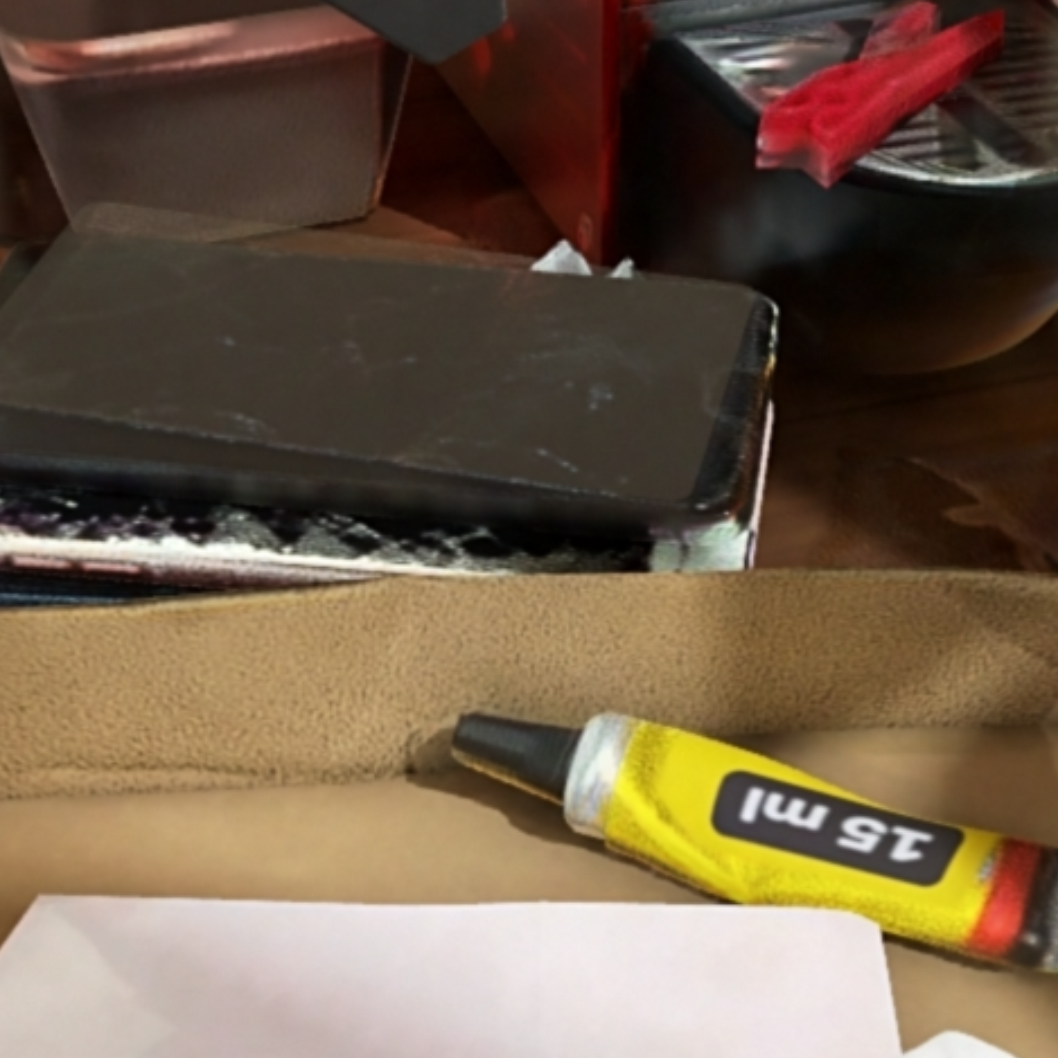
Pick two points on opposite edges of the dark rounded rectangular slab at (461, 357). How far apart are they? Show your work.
Real size ≈ 14.1 cm
Endpoints: (11, 293), (723, 395)
Size in the image = √((723 − 11)² + (395 − 293)²) = 719 px
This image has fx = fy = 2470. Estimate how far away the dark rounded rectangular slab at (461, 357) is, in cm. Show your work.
Distance = focal length × real size / size in the image = 2470 × 14.1 / 719 = 48.4 cm
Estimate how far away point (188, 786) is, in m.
0.40
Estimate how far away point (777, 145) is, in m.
0.47
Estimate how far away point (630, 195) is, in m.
0.54
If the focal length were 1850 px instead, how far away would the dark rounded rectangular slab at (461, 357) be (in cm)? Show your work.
Distance = focal length × real size / size in the image = 1850 × 14.1 / 719 = 36.3 cm
